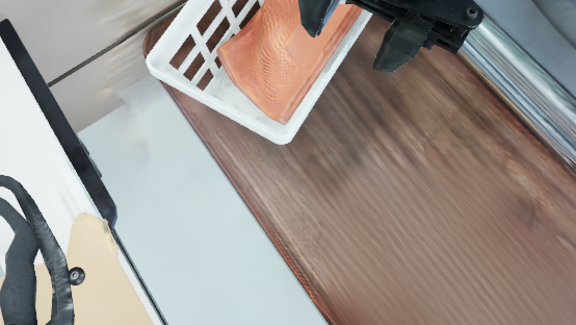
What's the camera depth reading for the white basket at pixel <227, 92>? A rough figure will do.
~0.45 m
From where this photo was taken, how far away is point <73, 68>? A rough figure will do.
~0.46 m
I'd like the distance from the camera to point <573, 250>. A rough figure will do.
~0.41 m
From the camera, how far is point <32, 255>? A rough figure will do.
~0.24 m
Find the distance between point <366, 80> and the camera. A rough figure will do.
~0.45 m
